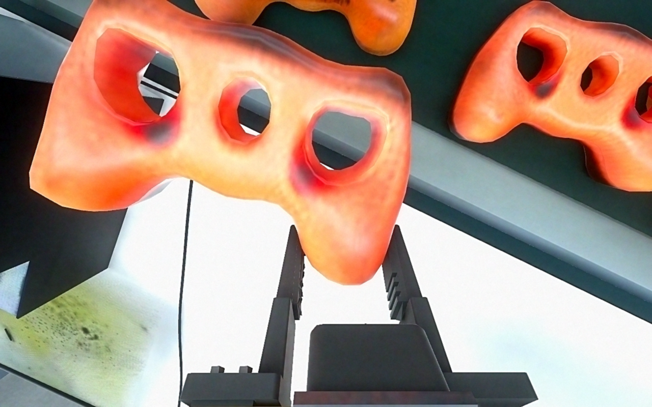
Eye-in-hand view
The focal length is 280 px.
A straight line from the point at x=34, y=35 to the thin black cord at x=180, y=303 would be 9.4 inches long.
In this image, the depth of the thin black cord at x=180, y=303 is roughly 10.8 inches.
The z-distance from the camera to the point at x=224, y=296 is 10.7 inches.
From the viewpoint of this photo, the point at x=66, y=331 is 11.9 inches away.
